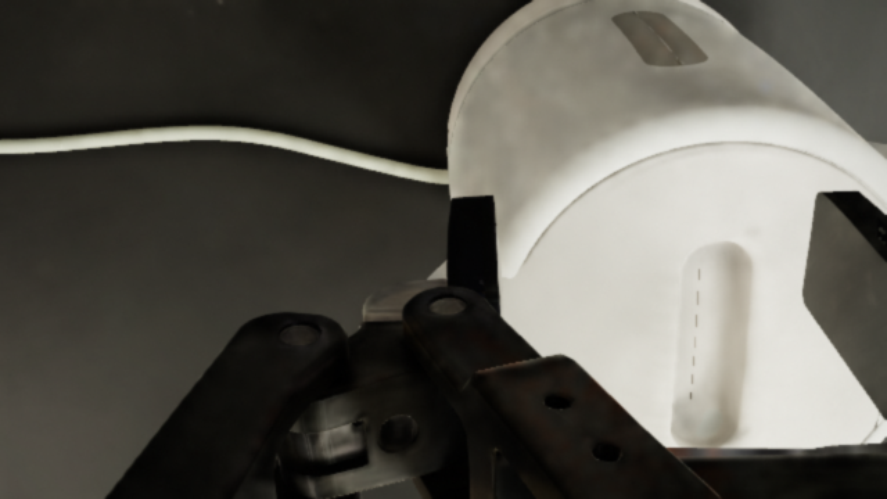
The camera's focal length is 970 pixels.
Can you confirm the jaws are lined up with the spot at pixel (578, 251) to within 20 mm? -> no
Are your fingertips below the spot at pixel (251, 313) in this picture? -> no
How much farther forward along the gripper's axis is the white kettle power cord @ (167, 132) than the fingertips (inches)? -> 9.2
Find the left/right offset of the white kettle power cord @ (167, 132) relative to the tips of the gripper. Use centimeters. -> left: 15.4
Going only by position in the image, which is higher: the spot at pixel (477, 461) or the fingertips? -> the fingertips
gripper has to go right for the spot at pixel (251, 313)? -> no
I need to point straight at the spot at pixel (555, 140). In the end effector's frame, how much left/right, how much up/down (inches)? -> left: 0.3; down: 0.4
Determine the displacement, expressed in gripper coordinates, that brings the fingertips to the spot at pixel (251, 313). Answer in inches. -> left: 5.0; down: 5.8; forward: 9.3
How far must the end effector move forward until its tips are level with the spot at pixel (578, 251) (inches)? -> 2.3
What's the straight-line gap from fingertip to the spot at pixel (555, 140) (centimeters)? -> 8.5
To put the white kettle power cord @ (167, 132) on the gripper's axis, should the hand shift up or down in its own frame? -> down
